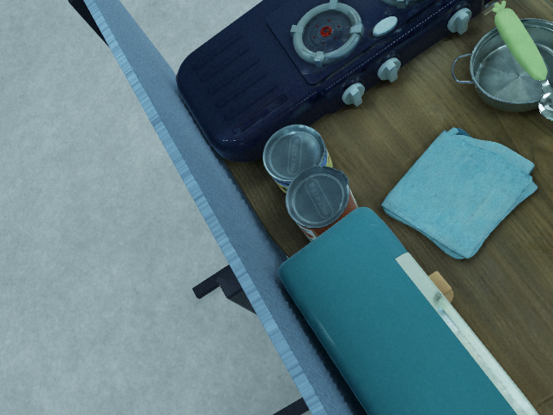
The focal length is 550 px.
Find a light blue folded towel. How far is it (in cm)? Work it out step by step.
Location: (433, 196)
Opposite edges: (424, 235), (502, 145)
Size in the image = sqrt((502 - 424)^2 + (235 - 145)^2) = 119 px
True size: about 12.6 cm
Distance = focal length * true size / size in the image = 550 * 12.6 / 119 = 58.2 cm
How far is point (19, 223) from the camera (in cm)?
169.4
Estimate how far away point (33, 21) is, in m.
1.93
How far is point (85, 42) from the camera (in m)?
1.81
